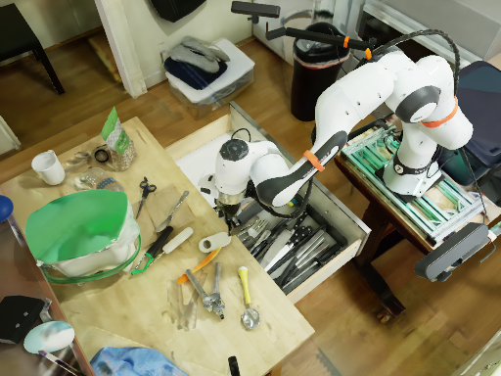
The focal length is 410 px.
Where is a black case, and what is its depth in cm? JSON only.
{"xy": [18, 309], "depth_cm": 97.5}
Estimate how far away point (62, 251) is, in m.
1.03
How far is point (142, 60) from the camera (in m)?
2.83
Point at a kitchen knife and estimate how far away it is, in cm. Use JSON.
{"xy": [274, 252], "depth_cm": 145.2}
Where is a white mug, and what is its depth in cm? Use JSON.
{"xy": [51, 174], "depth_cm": 137.7}
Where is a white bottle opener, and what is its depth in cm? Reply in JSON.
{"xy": [221, 236], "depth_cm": 129.4}
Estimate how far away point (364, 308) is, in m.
2.07
